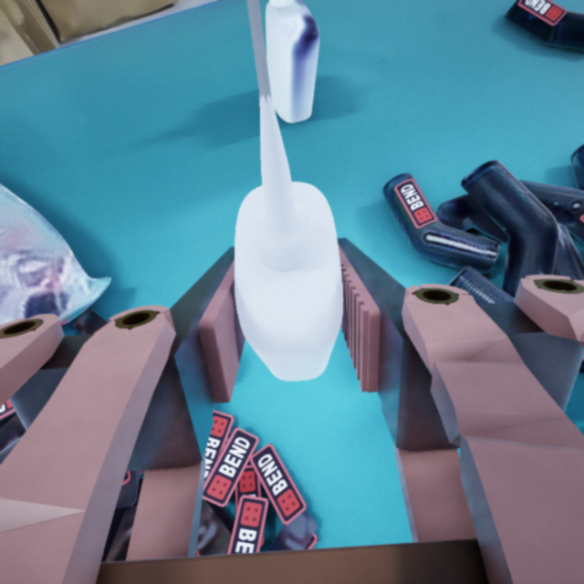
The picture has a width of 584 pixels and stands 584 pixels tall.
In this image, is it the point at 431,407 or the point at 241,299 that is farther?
the point at 241,299

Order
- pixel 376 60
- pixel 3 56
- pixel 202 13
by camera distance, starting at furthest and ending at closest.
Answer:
pixel 3 56, pixel 202 13, pixel 376 60

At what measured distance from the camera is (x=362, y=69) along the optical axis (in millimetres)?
272

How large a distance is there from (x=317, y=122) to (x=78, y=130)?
196 mm

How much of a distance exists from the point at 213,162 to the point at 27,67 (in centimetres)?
21.4

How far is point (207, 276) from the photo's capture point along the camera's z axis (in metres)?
0.08

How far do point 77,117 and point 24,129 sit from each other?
0.04m

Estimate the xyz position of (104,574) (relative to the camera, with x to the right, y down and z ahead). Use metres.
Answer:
(-0.013, 0.019, 0.021)

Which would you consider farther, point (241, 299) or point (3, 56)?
point (3, 56)

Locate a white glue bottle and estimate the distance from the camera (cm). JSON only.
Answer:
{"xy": [300, 265], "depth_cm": 7.3}

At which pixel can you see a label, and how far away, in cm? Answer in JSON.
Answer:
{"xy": [245, 539], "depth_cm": 14.3}

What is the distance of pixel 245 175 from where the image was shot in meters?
0.23

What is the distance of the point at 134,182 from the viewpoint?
23.0cm

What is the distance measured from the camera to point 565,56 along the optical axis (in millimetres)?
275

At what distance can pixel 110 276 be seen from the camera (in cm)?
20.3

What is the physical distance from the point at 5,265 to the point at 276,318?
0.17 meters

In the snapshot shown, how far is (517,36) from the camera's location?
0.938ft

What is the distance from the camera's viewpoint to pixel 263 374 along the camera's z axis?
178 millimetres

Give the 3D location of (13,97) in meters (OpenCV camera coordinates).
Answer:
(-0.243, -0.170, 0.266)
